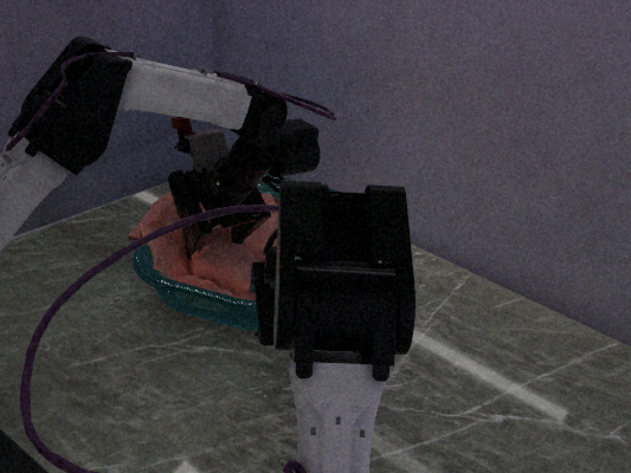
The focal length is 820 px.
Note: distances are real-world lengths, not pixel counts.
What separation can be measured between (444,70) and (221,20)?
472 mm

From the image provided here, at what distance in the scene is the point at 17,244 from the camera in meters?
1.246

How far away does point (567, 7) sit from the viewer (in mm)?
1069

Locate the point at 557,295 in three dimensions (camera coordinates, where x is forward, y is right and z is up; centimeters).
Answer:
(121.7, 35.6, -8.6)

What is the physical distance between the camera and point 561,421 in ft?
3.315

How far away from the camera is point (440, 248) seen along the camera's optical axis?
132.9 centimetres

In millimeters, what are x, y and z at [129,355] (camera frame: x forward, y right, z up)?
(1040, -236, -151)

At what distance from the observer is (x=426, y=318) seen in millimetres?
1177

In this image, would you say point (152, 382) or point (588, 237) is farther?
point (588, 237)

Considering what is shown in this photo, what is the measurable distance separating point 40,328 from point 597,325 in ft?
2.808

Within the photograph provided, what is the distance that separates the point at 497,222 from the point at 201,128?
632 millimetres

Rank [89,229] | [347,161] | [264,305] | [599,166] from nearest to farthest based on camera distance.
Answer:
1. [264,305]
2. [599,166]
3. [89,229]
4. [347,161]

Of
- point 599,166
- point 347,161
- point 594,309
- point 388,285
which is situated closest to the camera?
point 388,285

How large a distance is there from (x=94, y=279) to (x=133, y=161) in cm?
35.5

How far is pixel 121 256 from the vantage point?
63.4 cm

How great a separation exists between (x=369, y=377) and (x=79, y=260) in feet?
2.577

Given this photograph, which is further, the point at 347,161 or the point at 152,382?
the point at 347,161

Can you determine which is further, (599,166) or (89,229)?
(89,229)

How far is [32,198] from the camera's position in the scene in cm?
88.5

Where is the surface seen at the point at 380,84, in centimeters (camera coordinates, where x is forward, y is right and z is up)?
(130.2, 10.3, 24.1)

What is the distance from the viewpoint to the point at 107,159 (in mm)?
1425

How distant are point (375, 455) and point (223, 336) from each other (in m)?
0.278

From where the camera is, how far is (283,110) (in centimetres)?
103.6
